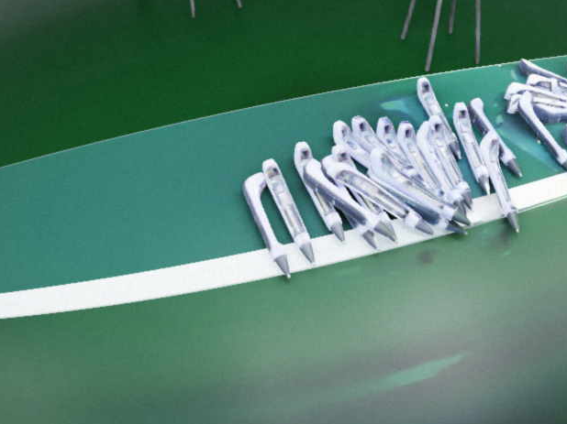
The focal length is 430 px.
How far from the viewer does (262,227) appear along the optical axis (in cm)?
59.9

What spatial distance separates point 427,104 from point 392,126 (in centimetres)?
11.3

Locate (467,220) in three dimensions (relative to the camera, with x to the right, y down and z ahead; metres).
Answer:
(0.257, 0.015, 0.558)

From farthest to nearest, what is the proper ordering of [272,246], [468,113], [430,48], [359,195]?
[430,48] > [468,113] > [359,195] > [272,246]

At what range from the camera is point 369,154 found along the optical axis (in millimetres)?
671

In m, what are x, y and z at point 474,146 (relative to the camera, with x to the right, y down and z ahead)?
(0.325, -0.105, 0.667)

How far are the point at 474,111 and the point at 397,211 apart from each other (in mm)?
265

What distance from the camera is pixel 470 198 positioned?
599mm

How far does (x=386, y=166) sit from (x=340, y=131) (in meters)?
0.099

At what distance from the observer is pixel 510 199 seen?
59.9cm

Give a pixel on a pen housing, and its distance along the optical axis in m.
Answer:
(467,199), 0.599 m

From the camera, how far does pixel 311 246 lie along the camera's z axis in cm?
58.4

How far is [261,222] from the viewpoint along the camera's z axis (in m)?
0.604

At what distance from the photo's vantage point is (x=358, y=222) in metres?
0.589

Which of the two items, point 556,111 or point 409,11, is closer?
point 556,111

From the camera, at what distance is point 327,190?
605mm

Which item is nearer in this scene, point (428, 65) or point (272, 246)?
point (272, 246)

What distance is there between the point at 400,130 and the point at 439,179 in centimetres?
10.8
